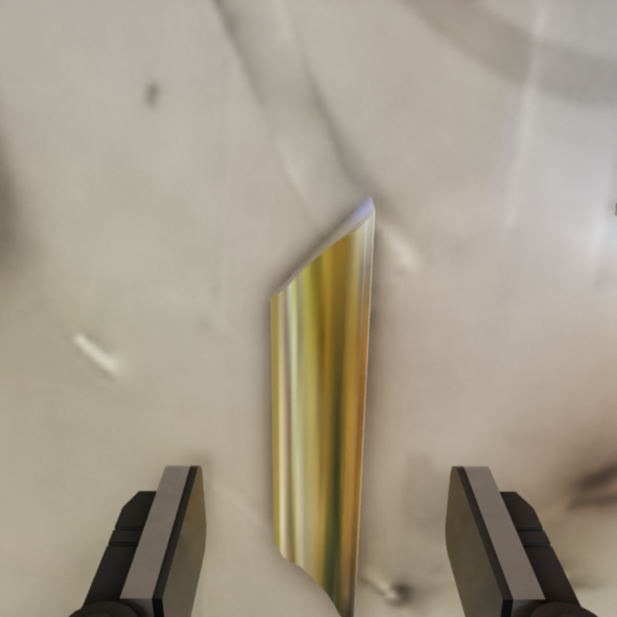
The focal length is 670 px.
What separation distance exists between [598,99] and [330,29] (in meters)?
0.06

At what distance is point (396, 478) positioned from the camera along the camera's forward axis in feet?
0.60

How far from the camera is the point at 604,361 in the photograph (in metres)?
0.17

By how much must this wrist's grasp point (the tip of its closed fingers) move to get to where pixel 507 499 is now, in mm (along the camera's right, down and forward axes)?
(35, -5, -7)

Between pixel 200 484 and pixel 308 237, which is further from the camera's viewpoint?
pixel 308 237

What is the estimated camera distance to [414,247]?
15.9 cm

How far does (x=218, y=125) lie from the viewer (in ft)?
0.49

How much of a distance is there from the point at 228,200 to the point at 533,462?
0.11 meters

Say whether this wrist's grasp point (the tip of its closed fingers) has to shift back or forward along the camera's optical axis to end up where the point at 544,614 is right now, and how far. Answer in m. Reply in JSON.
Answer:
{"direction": "back", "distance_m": 0.039}

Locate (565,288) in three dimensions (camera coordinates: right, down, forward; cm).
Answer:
(6.2, -0.5, 16.2)

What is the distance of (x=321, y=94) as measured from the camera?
14.5cm

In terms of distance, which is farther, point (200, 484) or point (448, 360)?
point (448, 360)

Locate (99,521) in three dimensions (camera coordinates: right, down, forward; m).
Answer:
(-0.060, 0.061, 0.192)

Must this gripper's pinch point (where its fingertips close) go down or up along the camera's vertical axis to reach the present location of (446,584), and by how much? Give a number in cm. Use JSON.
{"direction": "down", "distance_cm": 4.0}

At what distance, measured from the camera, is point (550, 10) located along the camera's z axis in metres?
0.14

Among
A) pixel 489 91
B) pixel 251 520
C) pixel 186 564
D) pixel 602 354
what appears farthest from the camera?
pixel 251 520

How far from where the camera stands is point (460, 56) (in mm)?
142

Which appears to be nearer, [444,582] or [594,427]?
[594,427]

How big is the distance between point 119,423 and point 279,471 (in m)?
0.04

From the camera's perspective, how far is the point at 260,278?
0.16 metres

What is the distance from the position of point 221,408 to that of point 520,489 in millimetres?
85

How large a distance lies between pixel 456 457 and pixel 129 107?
121mm

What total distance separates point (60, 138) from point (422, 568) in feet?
0.50

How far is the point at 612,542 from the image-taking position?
0.19m

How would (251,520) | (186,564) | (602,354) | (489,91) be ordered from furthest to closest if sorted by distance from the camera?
1. (251,520)
2. (602,354)
3. (489,91)
4. (186,564)

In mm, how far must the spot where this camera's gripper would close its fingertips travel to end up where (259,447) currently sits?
46

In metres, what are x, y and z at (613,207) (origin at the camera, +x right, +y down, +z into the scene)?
(0.070, -0.023, 0.154)
